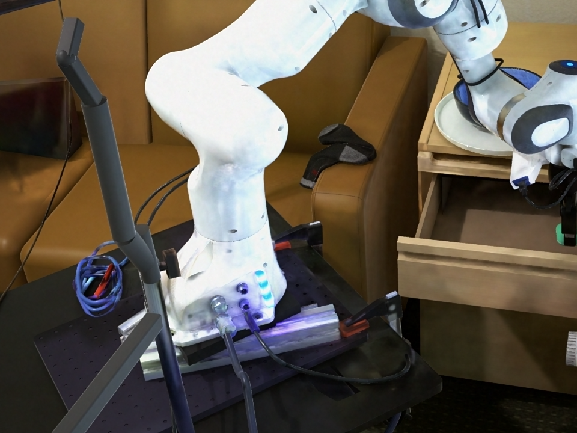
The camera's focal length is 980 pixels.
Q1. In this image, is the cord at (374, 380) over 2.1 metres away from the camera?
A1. no

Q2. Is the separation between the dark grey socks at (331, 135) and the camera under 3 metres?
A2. yes

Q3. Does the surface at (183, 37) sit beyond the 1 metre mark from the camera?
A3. yes

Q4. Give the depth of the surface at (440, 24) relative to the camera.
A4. 1.49 metres

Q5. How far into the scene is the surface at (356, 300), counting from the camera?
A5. 1.61 metres

